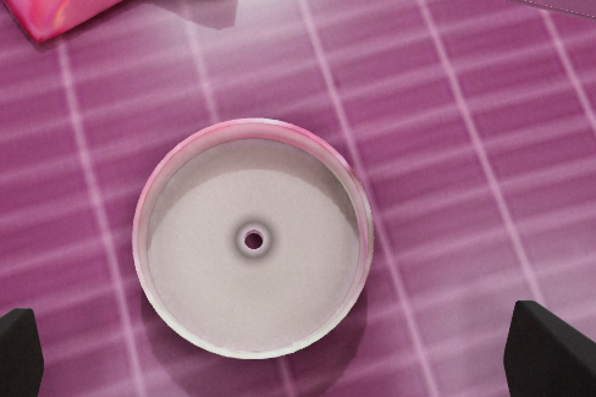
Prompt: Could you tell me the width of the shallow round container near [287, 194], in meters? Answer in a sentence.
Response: Measured across, the shallow round container near [287, 194] comes to 0.052 m.

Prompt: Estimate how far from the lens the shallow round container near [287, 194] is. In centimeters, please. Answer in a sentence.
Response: In camera coordinates, the shallow round container near [287, 194] has a depth of 15.7 cm.

